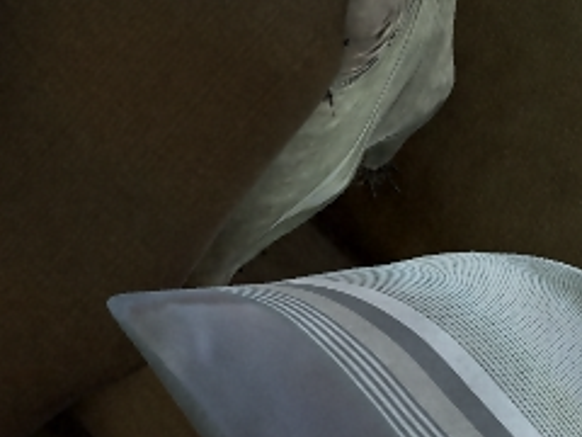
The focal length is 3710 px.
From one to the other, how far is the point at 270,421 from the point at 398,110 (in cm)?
44.5

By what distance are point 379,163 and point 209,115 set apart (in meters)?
0.39

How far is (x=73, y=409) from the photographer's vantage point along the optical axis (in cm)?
230.6

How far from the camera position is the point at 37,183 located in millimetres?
2200

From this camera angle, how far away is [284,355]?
2.09m

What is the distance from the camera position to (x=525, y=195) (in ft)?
8.85

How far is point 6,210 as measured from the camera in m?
2.21

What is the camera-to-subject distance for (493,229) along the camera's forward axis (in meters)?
2.71

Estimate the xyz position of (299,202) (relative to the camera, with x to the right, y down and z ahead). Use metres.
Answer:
(0.005, -0.010, 2.360)

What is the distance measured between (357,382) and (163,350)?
11.1 centimetres

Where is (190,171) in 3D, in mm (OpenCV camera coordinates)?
(-60, -28, 2196)

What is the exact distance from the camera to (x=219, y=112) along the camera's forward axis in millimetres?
2175

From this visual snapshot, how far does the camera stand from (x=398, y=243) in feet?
8.97

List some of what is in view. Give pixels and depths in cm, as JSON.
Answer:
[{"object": "striped pillow", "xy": [464, 411], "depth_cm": 211.9}]
